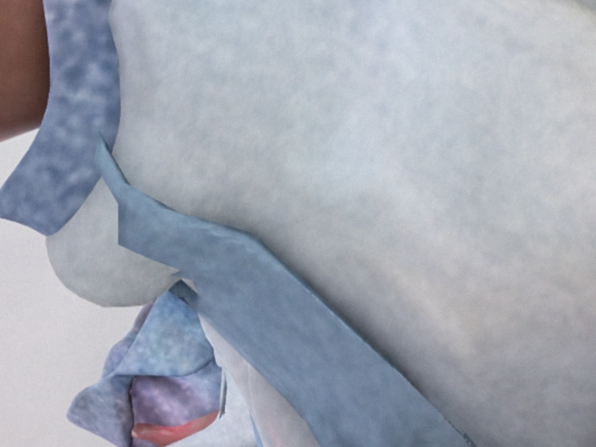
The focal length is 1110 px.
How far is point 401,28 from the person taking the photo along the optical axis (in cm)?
12.8

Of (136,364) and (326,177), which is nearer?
(326,177)

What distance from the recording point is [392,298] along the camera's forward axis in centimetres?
12.2

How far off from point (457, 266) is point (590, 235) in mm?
14

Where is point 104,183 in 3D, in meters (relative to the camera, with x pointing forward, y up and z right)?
(0.138, 0.005, -0.024)

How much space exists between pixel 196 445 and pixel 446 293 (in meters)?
0.16

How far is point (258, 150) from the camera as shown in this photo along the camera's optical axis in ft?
0.43

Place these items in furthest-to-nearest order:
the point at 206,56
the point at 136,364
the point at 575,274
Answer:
the point at 136,364 > the point at 206,56 > the point at 575,274

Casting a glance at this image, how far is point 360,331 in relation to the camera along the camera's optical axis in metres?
0.13

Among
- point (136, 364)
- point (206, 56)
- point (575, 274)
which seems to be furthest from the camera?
point (136, 364)

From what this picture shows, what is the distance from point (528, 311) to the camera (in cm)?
10.9

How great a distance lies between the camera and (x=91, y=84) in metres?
0.14

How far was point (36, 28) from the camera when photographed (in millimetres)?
147

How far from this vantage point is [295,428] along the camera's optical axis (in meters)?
0.15

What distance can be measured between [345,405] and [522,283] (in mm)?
33

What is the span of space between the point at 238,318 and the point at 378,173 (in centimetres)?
3.0

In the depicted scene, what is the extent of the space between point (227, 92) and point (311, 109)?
0.01 meters

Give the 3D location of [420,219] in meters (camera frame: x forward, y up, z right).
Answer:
(0.117, 0.000, 0.013)

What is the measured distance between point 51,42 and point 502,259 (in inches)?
2.49

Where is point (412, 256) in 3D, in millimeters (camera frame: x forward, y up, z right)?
(117, -4, 12)

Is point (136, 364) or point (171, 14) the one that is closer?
point (171, 14)

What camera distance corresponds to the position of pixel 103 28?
13.8cm
